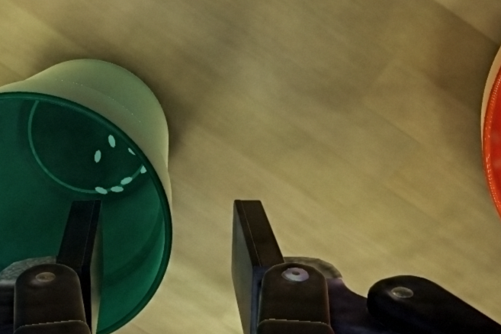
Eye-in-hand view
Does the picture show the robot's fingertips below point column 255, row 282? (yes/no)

No.

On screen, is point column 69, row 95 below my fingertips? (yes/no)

No.

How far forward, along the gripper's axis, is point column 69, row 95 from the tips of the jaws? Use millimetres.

Roughly 12 mm ahead of the tips.

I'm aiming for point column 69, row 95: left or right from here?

My answer: left.

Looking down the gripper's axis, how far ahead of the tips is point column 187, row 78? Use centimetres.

8.6 cm forward.

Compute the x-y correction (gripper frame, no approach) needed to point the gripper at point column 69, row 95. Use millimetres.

Move 25 mm left and 33 mm up.

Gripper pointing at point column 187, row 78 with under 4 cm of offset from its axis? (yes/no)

Yes

